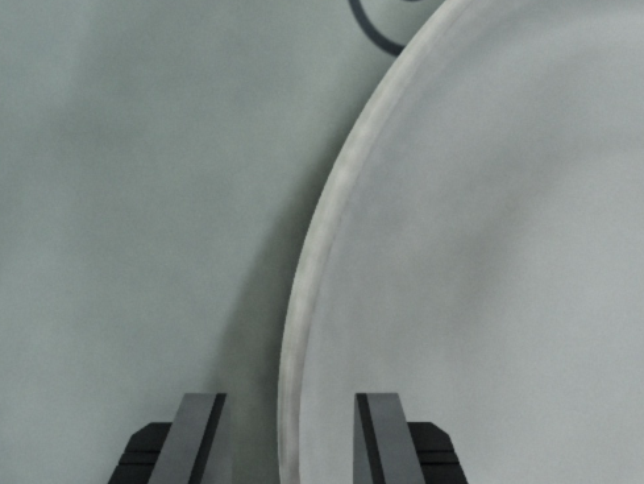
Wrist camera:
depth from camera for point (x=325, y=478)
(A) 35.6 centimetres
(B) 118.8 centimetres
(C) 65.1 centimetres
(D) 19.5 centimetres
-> (D)
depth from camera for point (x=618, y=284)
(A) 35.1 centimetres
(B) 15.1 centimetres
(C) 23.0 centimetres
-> (C)
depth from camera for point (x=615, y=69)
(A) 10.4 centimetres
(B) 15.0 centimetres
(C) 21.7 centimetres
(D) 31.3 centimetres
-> (C)
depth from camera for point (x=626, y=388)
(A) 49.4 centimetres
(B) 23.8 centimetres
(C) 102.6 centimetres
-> (B)
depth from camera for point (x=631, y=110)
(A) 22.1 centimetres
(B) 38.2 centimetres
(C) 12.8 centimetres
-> (A)
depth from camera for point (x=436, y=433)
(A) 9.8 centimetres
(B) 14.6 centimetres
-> (B)
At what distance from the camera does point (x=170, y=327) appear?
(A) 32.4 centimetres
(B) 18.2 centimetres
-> (B)
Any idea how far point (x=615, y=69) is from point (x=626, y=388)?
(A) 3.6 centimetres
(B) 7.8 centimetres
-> (B)
